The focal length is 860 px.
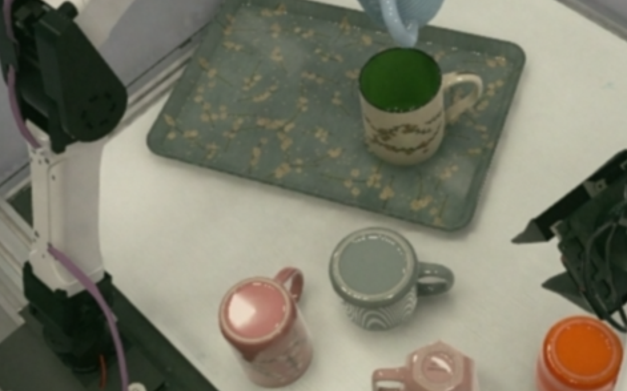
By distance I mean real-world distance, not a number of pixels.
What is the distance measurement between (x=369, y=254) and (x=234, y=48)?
437 millimetres

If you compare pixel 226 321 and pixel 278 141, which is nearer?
pixel 226 321

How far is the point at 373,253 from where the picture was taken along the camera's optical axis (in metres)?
0.950

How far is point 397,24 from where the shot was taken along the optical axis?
92.8 cm

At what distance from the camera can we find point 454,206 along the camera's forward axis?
1.059m

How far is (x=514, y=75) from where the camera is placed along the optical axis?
113.9 cm

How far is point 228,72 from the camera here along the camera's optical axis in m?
1.222

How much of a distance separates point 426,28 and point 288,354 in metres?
0.522

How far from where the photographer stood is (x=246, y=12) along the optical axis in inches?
50.30

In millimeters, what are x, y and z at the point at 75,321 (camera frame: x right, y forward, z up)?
(-247, 915, -131)

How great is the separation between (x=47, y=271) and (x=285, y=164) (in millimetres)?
352

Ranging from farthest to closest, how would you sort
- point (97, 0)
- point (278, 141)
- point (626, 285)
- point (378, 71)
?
point (278, 141) → point (378, 71) → point (97, 0) → point (626, 285)

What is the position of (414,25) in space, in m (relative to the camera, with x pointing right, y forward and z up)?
(0.114, 0.974, 0.191)

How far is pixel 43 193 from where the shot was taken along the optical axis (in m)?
0.829

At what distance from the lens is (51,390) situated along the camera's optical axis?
3.322 ft

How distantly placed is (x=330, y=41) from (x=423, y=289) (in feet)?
1.368

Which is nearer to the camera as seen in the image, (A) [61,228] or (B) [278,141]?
(A) [61,228]
